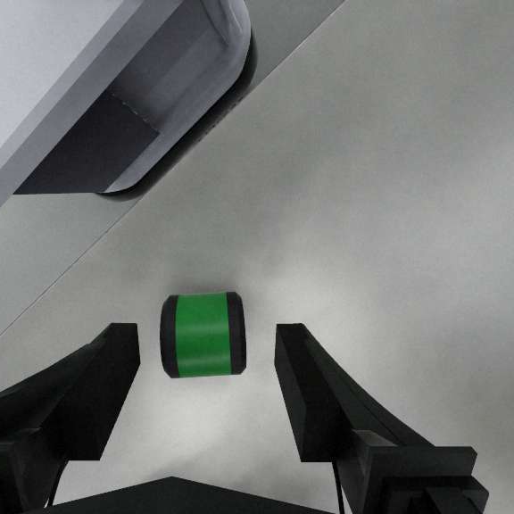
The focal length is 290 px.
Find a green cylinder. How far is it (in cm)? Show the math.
Location: (187, 336)
Edges: (159, 337), (245, 332)
Size in pixels = √((245 − 159)² + (337 − 332)²) = 86 px
True size ≈ 3.6 cm
Depth = focal length × true size / size in pixels = 290 × 3.6 / 86 = 12.1 cm
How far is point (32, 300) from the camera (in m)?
1.01
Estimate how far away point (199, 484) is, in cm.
3.8
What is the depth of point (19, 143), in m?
0.18
